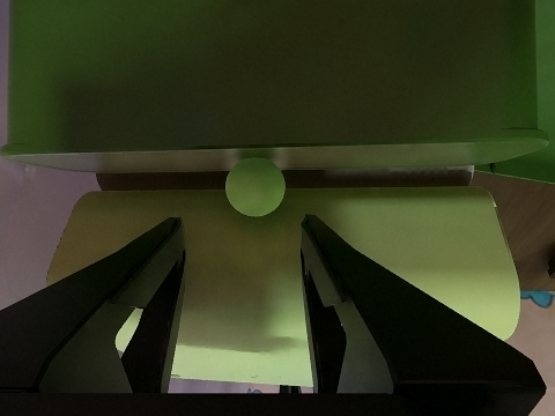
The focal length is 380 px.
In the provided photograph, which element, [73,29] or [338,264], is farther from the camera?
[73,29]

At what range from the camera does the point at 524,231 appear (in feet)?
1.680

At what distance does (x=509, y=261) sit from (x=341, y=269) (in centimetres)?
10.0

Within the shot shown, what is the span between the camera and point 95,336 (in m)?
0.065

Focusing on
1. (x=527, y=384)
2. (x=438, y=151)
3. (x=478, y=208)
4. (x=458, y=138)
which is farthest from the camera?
(x=478, y=208)

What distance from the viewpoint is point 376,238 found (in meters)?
0.158

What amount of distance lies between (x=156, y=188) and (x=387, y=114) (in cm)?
13.4

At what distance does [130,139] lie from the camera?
12.8 cm

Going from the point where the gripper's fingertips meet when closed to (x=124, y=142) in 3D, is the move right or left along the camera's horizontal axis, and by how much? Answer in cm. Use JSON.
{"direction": "left", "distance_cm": 4.2}

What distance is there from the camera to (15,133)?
0.133 m

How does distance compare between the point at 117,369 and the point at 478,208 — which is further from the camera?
the point at 478,208

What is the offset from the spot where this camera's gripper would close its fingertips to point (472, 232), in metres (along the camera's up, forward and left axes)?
(0.000, 0.027, -0.090)

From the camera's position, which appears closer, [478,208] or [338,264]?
[338,264]

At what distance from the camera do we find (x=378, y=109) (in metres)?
0.118

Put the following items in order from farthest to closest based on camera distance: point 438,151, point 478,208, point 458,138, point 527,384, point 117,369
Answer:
1. point 478,208
2. point 438,151
3. point 458,138
4. point 117,369
5. point 527,384

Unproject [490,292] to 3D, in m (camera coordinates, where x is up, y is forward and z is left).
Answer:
(-0.032, 0.143, -0.080)

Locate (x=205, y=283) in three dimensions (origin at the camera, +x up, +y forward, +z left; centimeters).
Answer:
(-3.2, 15.6, 3.0)

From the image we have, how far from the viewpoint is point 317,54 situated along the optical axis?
121mm

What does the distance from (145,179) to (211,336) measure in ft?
0.294

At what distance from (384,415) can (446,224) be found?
0.127 meters

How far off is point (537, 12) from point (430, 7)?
0.213 meters

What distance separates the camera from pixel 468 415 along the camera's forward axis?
0.054 meters

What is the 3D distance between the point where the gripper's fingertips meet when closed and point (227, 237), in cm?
3.9

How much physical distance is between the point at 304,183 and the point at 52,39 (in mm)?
122

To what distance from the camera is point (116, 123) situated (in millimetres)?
128

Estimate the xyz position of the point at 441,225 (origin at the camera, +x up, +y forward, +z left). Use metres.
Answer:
(-0.007, 0.158, -0.068)

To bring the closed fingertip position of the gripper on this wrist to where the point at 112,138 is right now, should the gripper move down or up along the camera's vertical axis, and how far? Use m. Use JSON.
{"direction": "up", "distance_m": 0.034}
